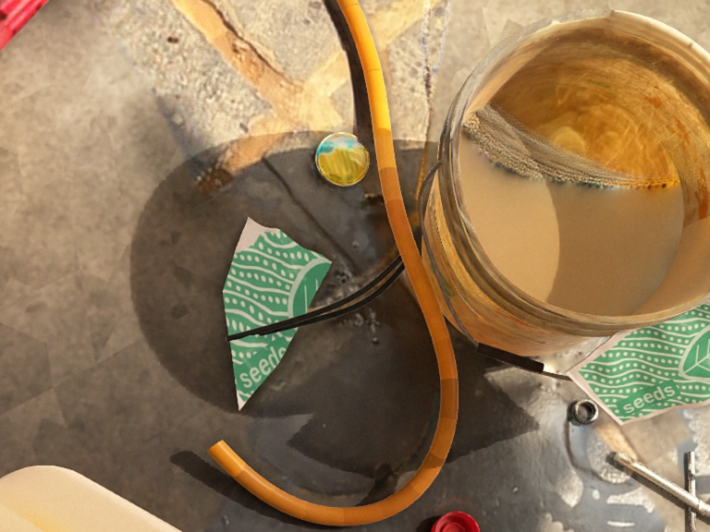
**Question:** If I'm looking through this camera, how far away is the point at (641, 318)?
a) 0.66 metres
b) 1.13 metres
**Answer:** b

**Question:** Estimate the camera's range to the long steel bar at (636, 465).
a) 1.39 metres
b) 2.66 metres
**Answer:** a

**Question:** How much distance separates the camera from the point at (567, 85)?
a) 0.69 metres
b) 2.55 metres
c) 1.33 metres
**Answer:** c

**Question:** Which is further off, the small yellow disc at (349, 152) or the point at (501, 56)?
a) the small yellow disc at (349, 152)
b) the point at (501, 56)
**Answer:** a

